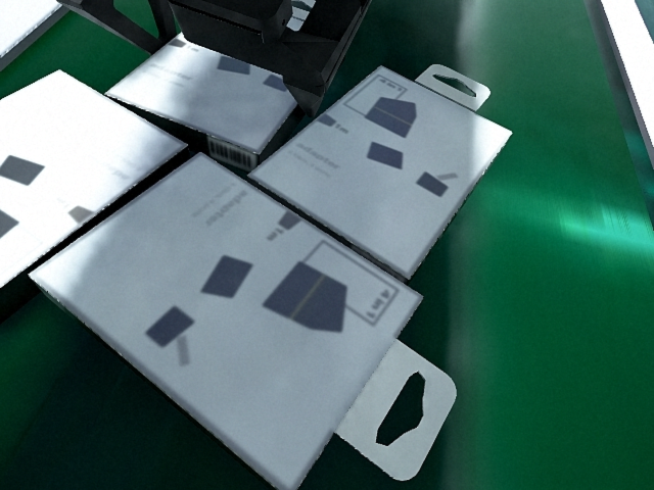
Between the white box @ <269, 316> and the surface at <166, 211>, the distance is 71 mm.
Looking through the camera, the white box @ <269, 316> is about 174 mm away.
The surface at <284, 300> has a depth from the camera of 179 mm.
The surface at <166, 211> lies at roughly 197 mm from the camera.
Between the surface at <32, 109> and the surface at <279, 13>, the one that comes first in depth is the surface at <279, 13>.
